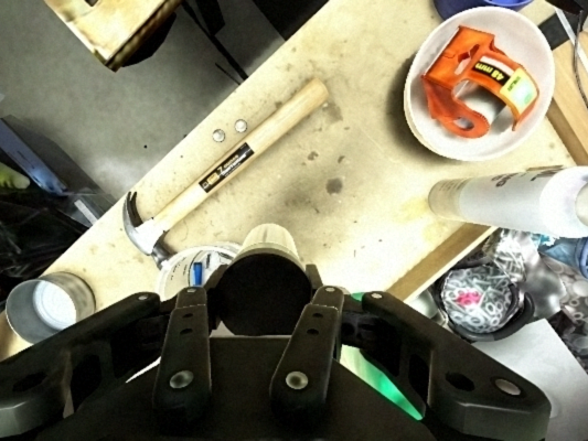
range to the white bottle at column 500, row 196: 20.8 cm
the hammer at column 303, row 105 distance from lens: 27.3 cm
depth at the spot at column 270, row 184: 30.2 cm
